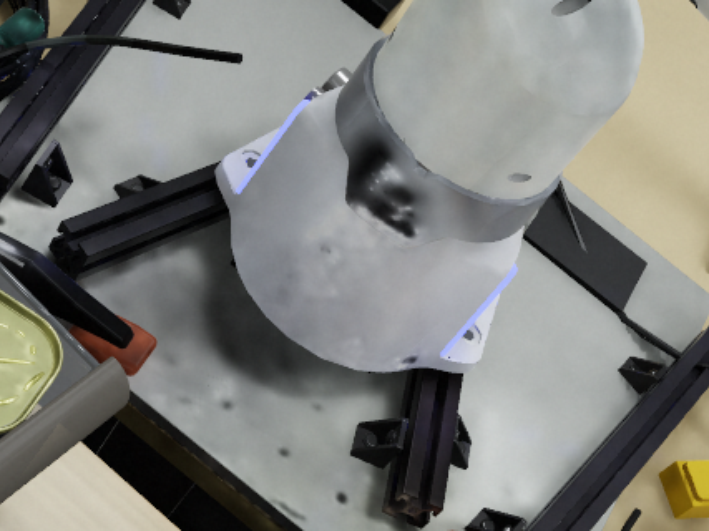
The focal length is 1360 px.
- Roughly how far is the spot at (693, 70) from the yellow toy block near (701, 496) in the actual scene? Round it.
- About 46 cm, straight-line.
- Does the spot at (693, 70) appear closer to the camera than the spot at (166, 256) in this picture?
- No
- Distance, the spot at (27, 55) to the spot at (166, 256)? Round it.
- Estimated: 14 cm.
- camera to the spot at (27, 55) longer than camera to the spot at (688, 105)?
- No
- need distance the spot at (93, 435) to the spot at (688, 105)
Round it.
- Just about 67 cm.
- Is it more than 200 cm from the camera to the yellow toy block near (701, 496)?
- No
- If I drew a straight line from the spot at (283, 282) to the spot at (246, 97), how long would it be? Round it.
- The distance is about 20 cm.
